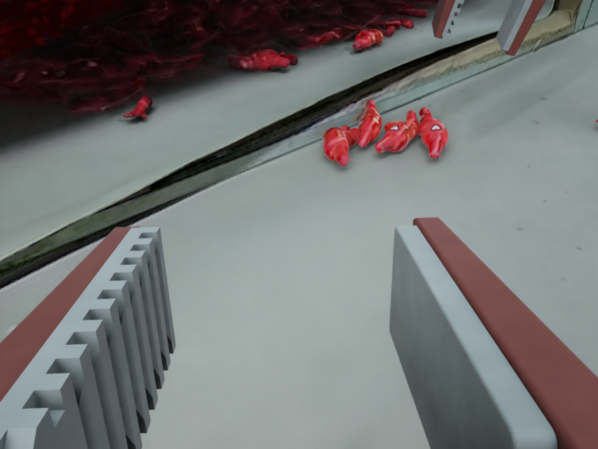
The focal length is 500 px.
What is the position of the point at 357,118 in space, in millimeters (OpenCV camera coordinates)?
(37, -67, 317)

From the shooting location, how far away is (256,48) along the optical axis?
0.353 metres

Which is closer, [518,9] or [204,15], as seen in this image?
[518,9]

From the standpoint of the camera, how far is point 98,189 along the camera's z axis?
0.758ft

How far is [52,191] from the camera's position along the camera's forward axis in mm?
234

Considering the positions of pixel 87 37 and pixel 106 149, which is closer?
pixel 106 149

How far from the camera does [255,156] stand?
278 mm

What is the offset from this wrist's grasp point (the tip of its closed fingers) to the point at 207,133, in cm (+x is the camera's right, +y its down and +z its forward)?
(-4.6, -5.8, 19.2)

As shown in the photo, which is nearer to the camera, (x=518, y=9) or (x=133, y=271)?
(x=133, y=271)

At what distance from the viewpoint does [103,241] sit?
0.067 m

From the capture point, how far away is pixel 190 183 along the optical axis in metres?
0.258

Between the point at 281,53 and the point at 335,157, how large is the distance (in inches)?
5.11

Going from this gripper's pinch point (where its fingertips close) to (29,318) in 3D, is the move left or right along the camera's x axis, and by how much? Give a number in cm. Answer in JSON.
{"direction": "left", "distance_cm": 2.4}

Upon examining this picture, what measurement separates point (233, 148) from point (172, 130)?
3.9cm

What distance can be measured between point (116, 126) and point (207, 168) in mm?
72

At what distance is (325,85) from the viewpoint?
0.305 m

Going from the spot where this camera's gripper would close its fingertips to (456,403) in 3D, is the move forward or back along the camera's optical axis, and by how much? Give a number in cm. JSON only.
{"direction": "back", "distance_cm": 2.8}

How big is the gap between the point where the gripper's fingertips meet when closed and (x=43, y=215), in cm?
18.1

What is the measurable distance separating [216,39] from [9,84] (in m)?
0.156

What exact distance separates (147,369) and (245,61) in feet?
1.022

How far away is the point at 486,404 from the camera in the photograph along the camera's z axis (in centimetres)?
3.9

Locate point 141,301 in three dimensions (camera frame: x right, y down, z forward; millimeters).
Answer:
(-19, 9, 61)

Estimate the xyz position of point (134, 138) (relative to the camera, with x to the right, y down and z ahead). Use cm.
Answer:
(-9.1, -4.8, 27.7)

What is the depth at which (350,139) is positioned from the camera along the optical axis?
28.4 cm

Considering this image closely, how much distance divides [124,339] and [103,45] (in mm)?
341

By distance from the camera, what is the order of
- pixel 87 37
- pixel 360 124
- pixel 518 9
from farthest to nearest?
pixel 87 37, pixel 360 124, pixel 518 9

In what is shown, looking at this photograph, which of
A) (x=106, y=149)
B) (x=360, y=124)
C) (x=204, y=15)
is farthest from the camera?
(x=204, y=15)
